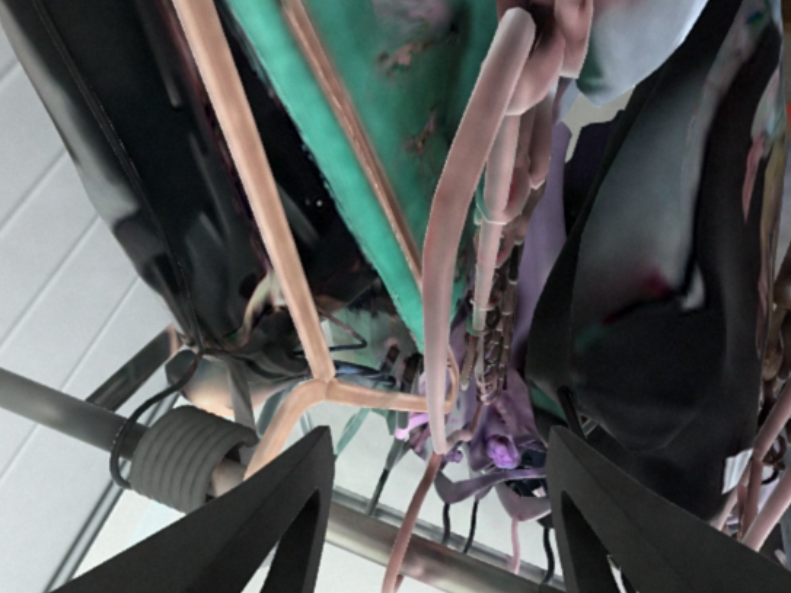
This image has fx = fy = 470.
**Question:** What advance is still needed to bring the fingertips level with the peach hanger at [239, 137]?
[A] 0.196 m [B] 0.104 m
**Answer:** B

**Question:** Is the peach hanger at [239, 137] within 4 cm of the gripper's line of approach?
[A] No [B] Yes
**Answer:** A

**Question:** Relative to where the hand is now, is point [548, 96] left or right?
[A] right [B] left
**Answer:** A

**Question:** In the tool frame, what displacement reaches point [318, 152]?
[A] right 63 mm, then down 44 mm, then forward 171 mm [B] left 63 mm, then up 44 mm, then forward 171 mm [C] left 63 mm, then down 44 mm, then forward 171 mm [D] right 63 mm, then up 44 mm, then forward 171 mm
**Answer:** B

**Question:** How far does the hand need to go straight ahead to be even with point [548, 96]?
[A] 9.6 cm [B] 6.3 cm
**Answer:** B

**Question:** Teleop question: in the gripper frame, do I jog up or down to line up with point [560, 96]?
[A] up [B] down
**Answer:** A

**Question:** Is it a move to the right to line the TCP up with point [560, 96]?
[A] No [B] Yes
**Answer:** B

